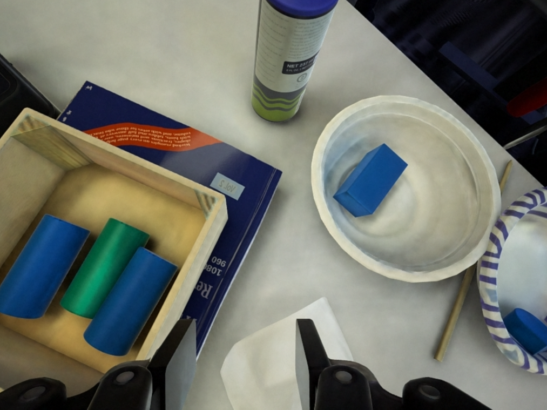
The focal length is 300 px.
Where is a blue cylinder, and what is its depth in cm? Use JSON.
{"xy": [141, 281], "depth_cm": 18.3}
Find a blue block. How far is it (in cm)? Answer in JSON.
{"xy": [376, 181], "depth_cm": 25.9}
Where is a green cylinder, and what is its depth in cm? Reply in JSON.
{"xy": [102, 278], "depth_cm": 18.5}
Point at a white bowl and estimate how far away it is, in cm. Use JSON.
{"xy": [451, 213], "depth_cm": 27.0}
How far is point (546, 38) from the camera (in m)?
1.38
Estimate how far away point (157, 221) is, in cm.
22.3
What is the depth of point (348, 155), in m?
0.29
